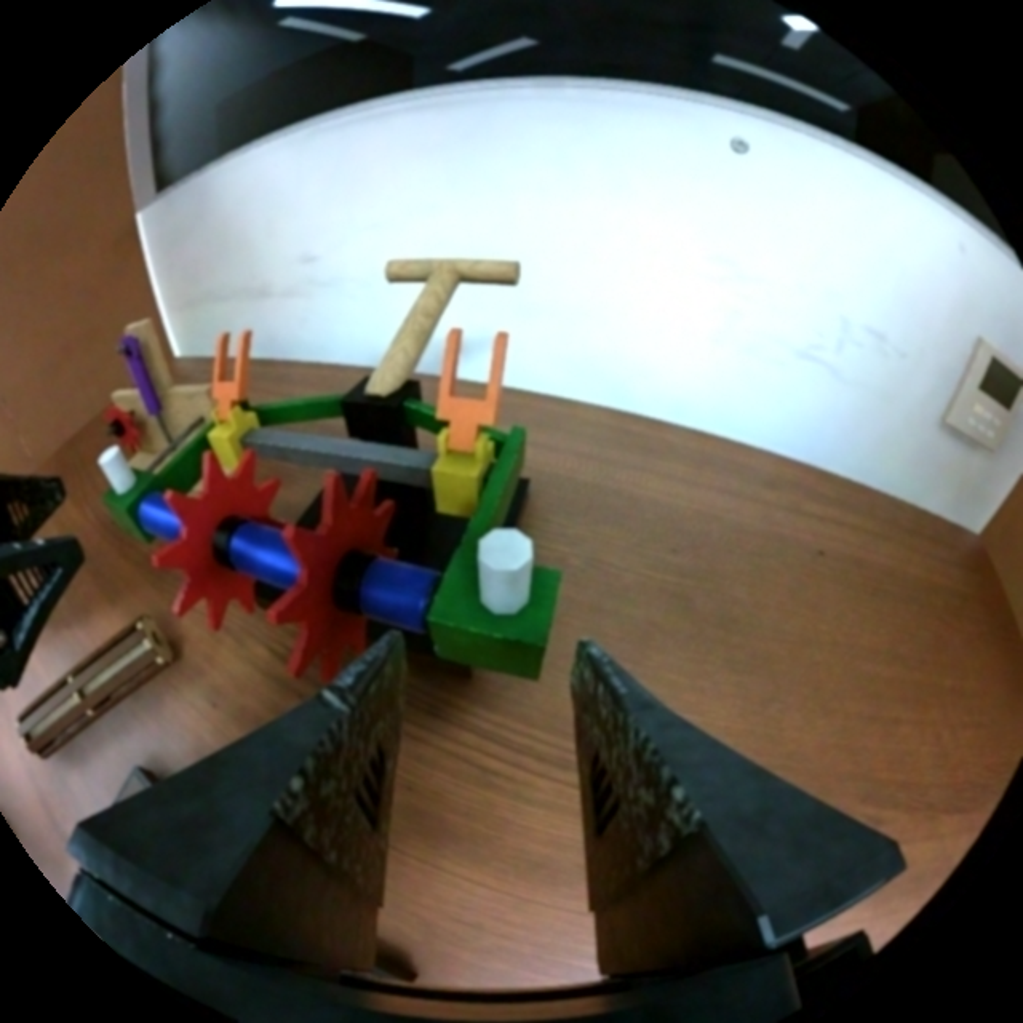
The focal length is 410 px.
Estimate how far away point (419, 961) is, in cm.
11.3
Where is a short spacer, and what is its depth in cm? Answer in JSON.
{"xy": [390, 603], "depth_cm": 12.7}
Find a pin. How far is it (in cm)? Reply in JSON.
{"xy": [509, 573], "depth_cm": 10.3}
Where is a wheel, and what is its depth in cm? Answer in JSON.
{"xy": [222, 509], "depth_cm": 14.4}
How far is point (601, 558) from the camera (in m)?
0.311
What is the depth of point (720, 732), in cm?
21.0
